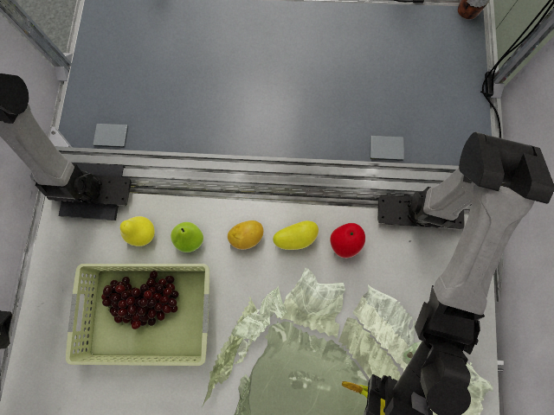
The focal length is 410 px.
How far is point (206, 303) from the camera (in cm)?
86.4
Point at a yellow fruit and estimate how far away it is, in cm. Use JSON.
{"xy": [131, 233], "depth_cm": 91.8}
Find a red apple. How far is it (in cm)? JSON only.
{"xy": [350, 245], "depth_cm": 89.8}
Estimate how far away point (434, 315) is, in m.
0.597
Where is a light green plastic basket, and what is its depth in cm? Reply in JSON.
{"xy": [178, 331], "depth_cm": 92.9}
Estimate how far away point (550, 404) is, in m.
0.744
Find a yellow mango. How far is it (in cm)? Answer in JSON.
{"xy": [302, 233], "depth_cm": 91.6}
